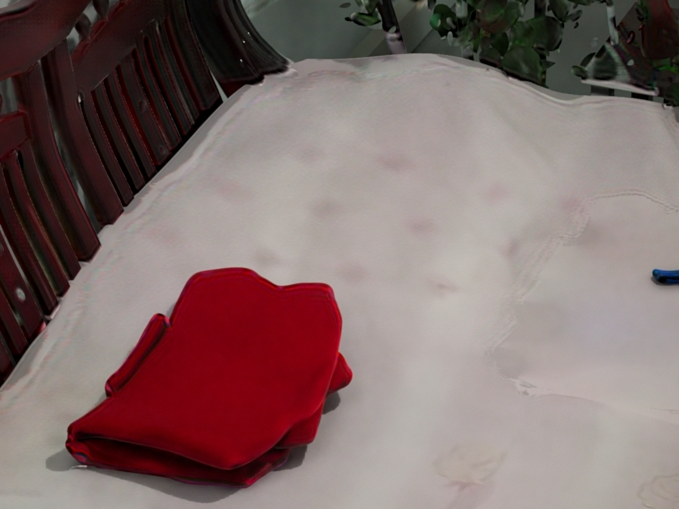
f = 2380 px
So is the blue trinket at (673, 279) further from the camera than 4.8 metres, would you say? Return JSON.
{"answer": false}
How far away from the viewer does pixel (262, 110) sit in metres? Return JSON.
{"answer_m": 4.12}
How do pixel (216, 98) and pixel (486, 315) compare, which is closer to the camera? Return JSON.
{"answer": "pixel (486, 315)"}
Give the depth of the folded red cloth at (263, 337) relative to the camera. [metres] Return JSON.
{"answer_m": 3.44}
What is the distance between the camera and pixel (9, 424) in metres? Return JSON.
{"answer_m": 3.44}
Can you tell how far pixel (644, 462) is from the camera in metres? Return JSON.
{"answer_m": 3.27}
